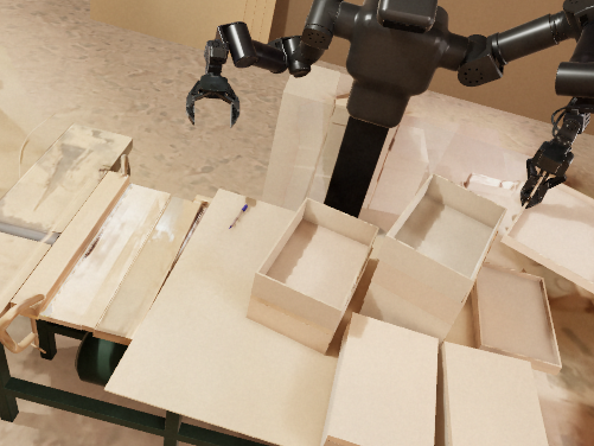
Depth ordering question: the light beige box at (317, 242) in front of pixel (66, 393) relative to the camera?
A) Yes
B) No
A
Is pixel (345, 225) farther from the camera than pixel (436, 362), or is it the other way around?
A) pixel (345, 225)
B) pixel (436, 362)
A
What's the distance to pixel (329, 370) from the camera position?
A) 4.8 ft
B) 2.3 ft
A
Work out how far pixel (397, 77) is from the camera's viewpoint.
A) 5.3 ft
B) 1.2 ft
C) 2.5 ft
A
